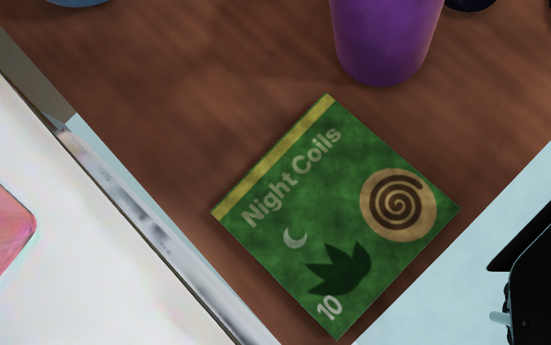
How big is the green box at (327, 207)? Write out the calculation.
True size: about 13.9 cm
Opposite edges: (268, 151), (398, 274)
Apparent size = sqrt((398 - 268)^2 + (274 - 151)^2) = 179 px
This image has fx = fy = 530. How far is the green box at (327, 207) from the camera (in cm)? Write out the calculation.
Depth = focal length * true size / apparent size = 530 * 13.9 / 179 = 41.2 cm
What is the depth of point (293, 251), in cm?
41.0
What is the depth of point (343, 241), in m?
0.406
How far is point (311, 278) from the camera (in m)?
0.404
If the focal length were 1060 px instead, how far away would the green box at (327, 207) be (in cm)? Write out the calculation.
Depth = focal length * true size / apparent size = 1060 * 13.9 / 179 = 82.3 cm
